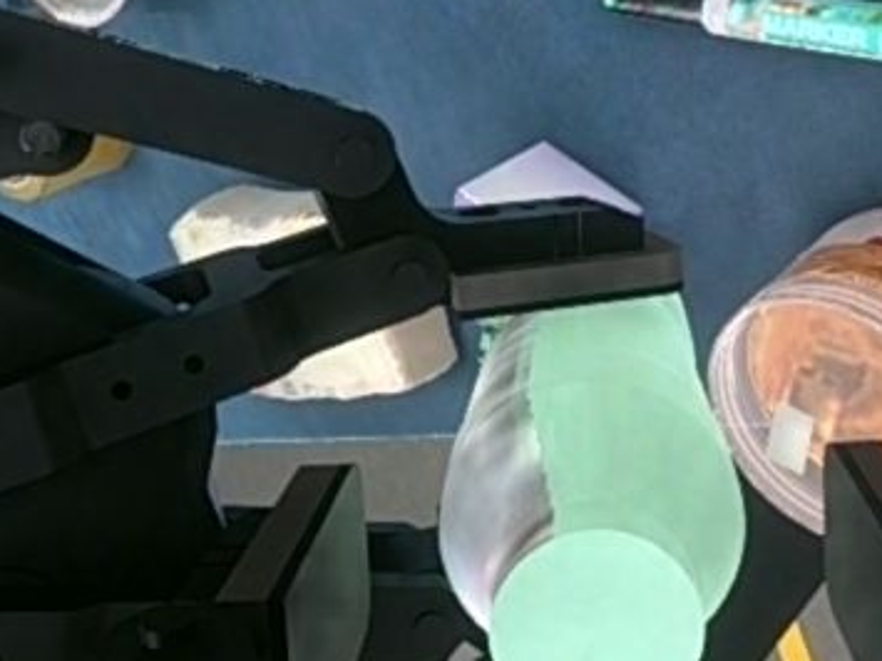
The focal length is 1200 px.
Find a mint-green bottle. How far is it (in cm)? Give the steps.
Pixel: (522, 418)
Endpoints: (447, 469), (730, 456)
Apparent size = sqrt((730 - 447)^2 + (469 - 456)^2) = 283 px
Real size: about 3.4 cm
Distance from the camera = focal length * real size / apparent size = 1200 * 3.4 / 283 = 14.4 cm
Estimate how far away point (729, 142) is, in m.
0.414
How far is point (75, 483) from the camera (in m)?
0.156
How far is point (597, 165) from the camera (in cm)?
45.5
